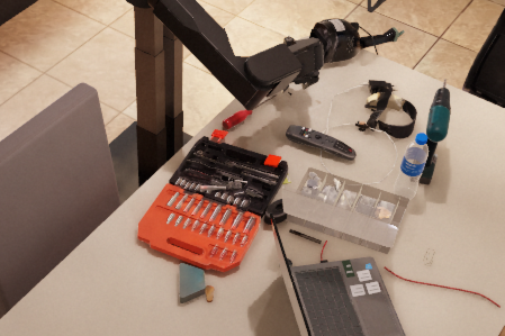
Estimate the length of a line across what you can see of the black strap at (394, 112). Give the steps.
Physical size ~ 15.4 cm
Edges: (365, 104), (416, 119)
Size in pixels = sqrt((416 - 365)**2 + (119 - 104)**2) = 53 px
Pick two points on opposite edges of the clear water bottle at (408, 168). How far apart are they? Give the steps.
Physical size ~ 5.4 cm
Edges: (400, 166), (421, 173)
Size in pixels = sqrt((421 - 400)**2 + (173 - 166)**2) = 22 px
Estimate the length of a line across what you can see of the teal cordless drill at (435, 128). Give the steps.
Physical size ~ 5.3 cm
Edges: (426, 127), (448, 130)
Size in pixels = sqrt((448 - 426)**2 + (130 - 127)**2) = 22 px
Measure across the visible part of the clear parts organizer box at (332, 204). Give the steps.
Physical size ~ 27.3 cm
Edges: (282, 188), (399, 226)
Size in pixels = sqrt((399 - 282)**2 + (226 - 188)**2) = 123 px
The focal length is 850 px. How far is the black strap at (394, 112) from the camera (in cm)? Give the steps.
Depth = focal length * physical size / size in pixels = 850 * 15.4 / 53 = 247.0 cm
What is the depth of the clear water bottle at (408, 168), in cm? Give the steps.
Depth = focal length * physical size / size in pixels = 850 * 5.4 / 22 = 208.6 cm
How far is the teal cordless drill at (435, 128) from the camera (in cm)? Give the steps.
Depth = focal length * physical size / size in pixels = 850 * 5.3 / 22 = 204.8 cm
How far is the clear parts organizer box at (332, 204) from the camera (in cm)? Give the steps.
Depth = focal length * physical size / size in pixels = 850 * 27.3 / 123 = 188.7 cm
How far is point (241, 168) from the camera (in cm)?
221.7
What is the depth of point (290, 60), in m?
2.082
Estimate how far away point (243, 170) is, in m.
2.206
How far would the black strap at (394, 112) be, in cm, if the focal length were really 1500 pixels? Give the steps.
Depth = focal length * physical size / size in pixels = 1500 * 15.4 / 53 = 435.8 cm
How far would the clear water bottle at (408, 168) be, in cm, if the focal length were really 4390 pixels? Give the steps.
Depth = focal length * physical size / size in pixels = 4390 * 5.4 / 22 = 1077.5 cm
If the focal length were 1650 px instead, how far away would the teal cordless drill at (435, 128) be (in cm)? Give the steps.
Depth = focal length * physical size / size in pixels = 1650 * 5.3 / 22 = 397.5 cm
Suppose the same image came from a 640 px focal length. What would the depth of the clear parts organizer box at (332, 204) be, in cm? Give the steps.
Depth = focal length * physical size / size in pixels = 640 * 27.3 / 123 = 142.0 cm
